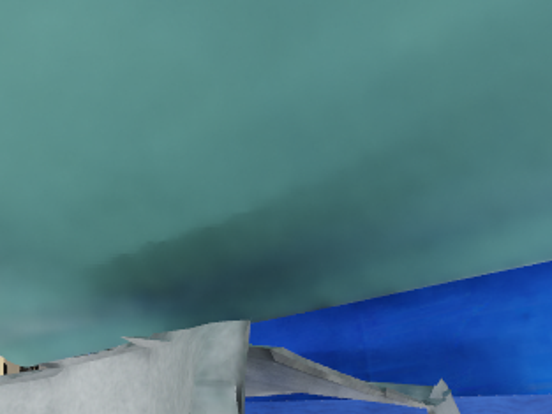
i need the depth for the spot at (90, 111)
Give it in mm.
255 mm

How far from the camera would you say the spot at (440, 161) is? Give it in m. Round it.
0.30 m

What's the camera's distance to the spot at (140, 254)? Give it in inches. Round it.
15 in

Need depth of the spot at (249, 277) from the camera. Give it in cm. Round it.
43 cm

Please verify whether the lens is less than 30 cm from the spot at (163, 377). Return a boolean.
True

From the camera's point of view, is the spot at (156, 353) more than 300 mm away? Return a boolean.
False

